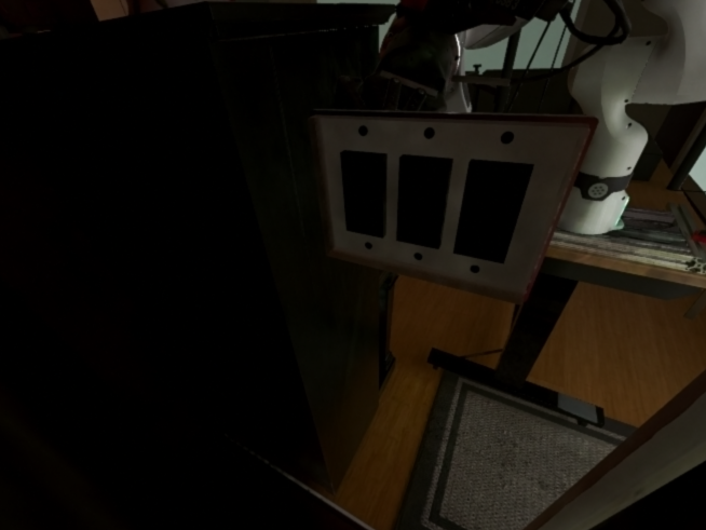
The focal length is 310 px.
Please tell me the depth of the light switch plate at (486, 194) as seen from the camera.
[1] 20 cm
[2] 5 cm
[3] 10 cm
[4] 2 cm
1
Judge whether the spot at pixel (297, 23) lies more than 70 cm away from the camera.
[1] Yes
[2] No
2
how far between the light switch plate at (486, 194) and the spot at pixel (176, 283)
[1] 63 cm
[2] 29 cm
1
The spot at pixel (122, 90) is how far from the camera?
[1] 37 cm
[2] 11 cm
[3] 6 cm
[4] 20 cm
1
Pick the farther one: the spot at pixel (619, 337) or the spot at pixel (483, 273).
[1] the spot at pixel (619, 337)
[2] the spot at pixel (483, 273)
1
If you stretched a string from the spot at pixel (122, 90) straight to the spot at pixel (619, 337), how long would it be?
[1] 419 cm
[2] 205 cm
2
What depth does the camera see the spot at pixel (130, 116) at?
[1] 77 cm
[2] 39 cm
2
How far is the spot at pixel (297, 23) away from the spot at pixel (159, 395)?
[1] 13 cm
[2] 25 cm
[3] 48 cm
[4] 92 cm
4
